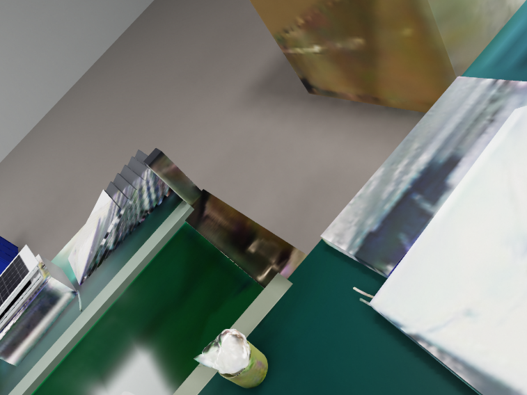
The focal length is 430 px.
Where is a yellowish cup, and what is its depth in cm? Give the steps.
Pixel: (257, 368)
Edges: (233, 382), (261, 353)
Apparent span = √((261 − 233)² + (382 − 353)²) = 40 px
Real span ≈ 6.6 cm
Depth = focal length × real span ÷ apparent span = 430 × 6.6 ÷ 40 = 71.0 cm
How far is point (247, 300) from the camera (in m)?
0.850
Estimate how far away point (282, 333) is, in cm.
73.0
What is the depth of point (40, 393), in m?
1.088
